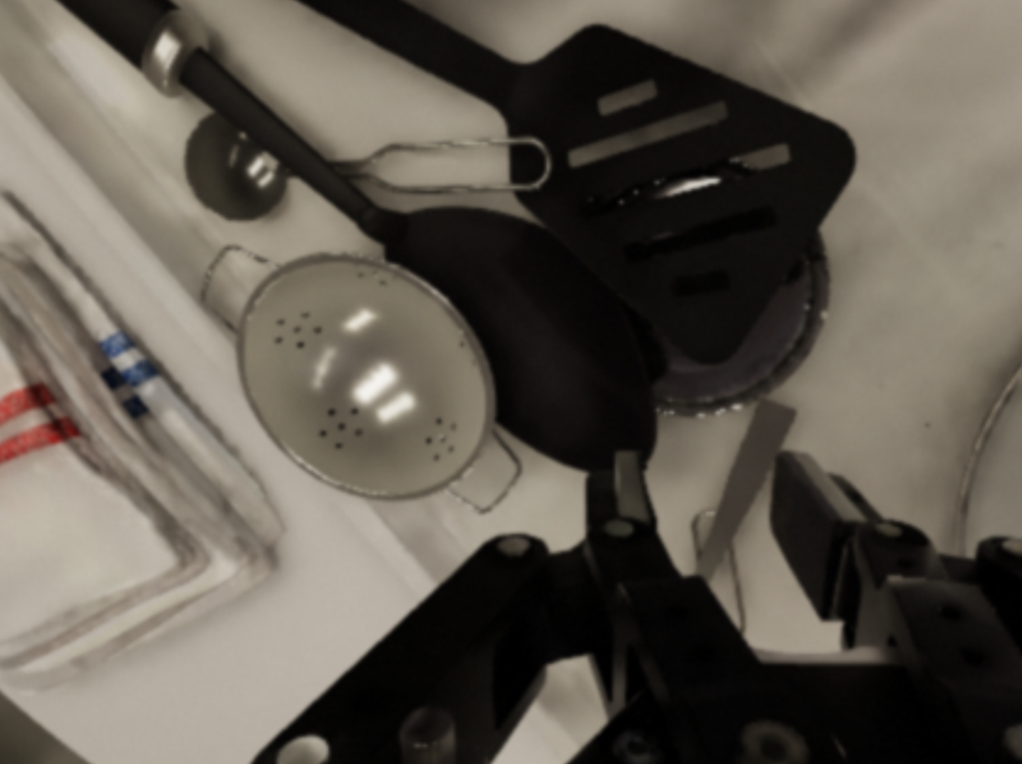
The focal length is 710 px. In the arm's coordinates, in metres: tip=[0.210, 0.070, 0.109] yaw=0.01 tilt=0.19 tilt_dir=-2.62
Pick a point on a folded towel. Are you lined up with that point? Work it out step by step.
Folded towel: pixel (25, 503)
Where the gripper would land: (703, 348)
Gap right in the image ~ -0.284 m
Gap up in the image ~ -0.078 m
Image right, in the arm's axes = (cos(yaw), sin(yaw)) = (cos(0.01), sin(0.01)) = (1.000, 0.010)
Image up, in the arm's axes = (-sin(yaw), cos(yaw)) = (-0.010, 1.000)
Move = gap right * image right + gap up * image up = -0.284 * (1.000, 0.010) + (-0.078) * (-0.010, 1.000) = (-0.283, -0.081) m
Goal = tip + move = (0.210, 0.070) + (-0.283, -0.081) = (-0.073, -0.011) m
Length of the move = sqrt((-0.283)**2 + (-0.081)**2) = 0.294 m
Lined up (within 0.02 m)? 0.294 >= 0.02, so no
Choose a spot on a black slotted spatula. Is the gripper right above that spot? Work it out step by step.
Black slotted spatula: pixel (611, 64)
Where the gripper would land: (703, 348)
Gap right in the image ~ -0.036 m
Gap up in the image ~ 0.096 m
Image right, in the arm's axes = (cos(yaw), sin(yaw)) = (cos(0.01), sin(0.01)) = (1.000, 0.010)
Image up, in the arm's axes = (-sin(yaw), cos(yaw)) = (-0.010, 1.000)
Move = gap right * image right + gap up * image up = -0.036 * (1.000, 0.010) + 0.096 * (-0.010, 1.000) = (-0.037, 0.096) m
Goal = tip + move = (0.210, 0.070) + (-0.037, 0.096) = (0.173, 0.166) m
Length of the move = sqrt((-0.037)**2 + 0.096**2) = 0.103 m
Lined up (within 0.02 m)? 0.103 >= 0.02, so no
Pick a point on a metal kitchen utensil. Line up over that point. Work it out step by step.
Metal kitchen utensil: pixel (368, 341)
Where the gripper would land: (703, 348)
Gap right in the image ~ -0.134 m
Gap up in the image ~ -0.007 m
Image right, in the arm's axes = (cos(yaw), sin(yaw)) = (cos(0.01), sin(0.01)) = (1.000, 0.010)
Image up, in the arm's axes = (-sin(yaw), cos(yaw)) = (-0.010, 1.000)
Move = gap right * image right + gap up * image up = -0.134 * (1.000, 0.010) + (-0.007) * (-0.010, 1.000) = (-0.134, -0.008) m
Goal = tip + move = (0.210, 0.070) + (-0.134, -0.008) = (0.076, 0.062) m
Length of the move = sqrt((-0.134)**2 + (-0.008)**2) = 0.134 m
Already lined up (within 0.02 m)? 0.134 >= 0.02, so no
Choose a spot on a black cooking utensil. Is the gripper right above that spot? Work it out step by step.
Black cooking utensil: pixel (574, 341)
Where the gripper would land: (703, 348)
Gap right in the image ~ -0.048 m
Gap up in the image ~ 0.000 m
Image right, in the arm's axes = (cos(yaw), sin(yaw)) = (cos(0.01), sin(0.01)) = (1.000, 0.010)
Image up, in the arm's axes = (-sin(yaw), cos(yaw)) = (-0.010, 1.000)
Move = gap right * image right + gap up * image up = -0.048 * (1.000, 0.010) + 0.000 * (-0.010, 1.000) = (-0.048, 0.000) m
Goal = tip + move = (0.210, 0.070) + (-0.048, 0.000) = (0.162, 0.070) m
Length of the move = sqrt((-0.048)**2 + 0.000**2) = 0.048 m
Lined up (within 0.02 m)? 0.048 >= 0.02, so no
